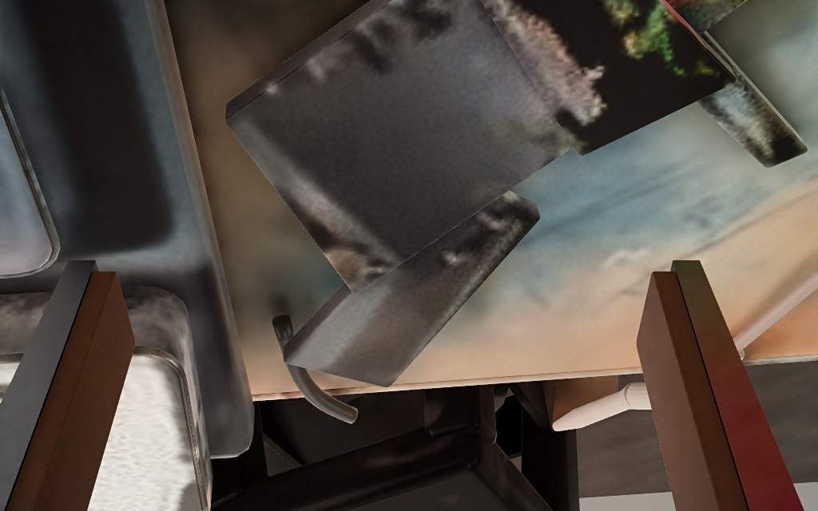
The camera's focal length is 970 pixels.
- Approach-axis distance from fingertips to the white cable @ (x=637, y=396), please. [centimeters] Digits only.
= 8.4
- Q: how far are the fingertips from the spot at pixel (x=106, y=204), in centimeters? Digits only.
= 5.4
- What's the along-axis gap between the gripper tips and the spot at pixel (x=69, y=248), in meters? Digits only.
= 0.027
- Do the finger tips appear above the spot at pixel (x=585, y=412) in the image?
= yes
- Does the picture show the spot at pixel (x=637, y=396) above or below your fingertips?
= below
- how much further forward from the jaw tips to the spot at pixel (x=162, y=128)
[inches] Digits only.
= 1.1
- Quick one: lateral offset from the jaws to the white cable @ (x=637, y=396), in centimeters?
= right 6.9
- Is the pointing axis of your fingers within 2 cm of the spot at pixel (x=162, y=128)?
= no
